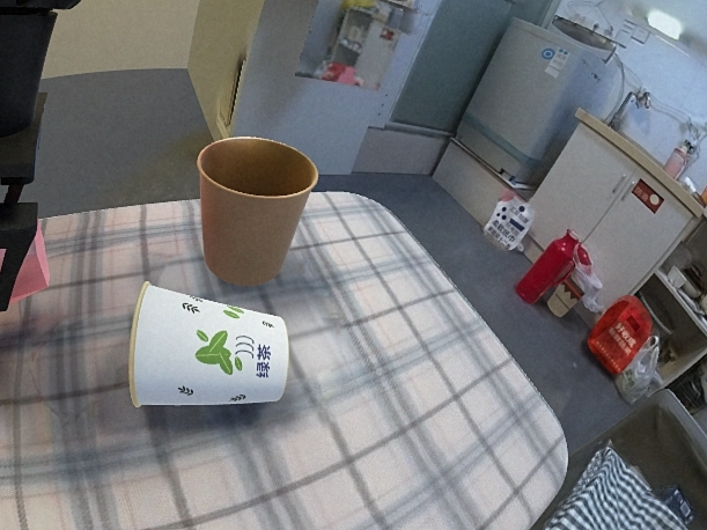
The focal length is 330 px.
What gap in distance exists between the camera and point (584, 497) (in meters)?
0.368

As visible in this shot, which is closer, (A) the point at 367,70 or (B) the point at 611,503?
(B) the point at 611,503

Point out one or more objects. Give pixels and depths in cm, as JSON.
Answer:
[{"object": "red thermos flask", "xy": [562, 256], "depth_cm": 114.3}, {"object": "white printed paper cup", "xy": [253, 362], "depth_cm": 16.2}, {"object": "brown paper cup", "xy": [242, 174], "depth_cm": 26.8}]

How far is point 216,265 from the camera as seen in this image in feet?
0.808

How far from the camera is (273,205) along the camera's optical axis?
20.6 cm

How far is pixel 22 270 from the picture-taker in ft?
0.393

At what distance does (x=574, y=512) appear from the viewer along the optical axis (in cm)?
34.8

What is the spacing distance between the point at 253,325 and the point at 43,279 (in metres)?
0.137

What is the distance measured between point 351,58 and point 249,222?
1.184m

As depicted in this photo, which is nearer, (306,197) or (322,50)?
(306,197)

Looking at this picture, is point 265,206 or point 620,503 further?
point 620,503

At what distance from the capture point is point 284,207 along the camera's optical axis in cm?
21.3

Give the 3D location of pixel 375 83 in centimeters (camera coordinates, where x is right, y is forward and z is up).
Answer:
(9.0, 125.4, 76.4)

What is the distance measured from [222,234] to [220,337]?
0.293ft

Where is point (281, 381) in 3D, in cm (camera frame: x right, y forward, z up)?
(-3.9, 17.1, -6.4)

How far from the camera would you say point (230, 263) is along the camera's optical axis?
0.784ft

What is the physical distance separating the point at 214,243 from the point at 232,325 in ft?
0.295

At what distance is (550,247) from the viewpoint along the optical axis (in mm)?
1193
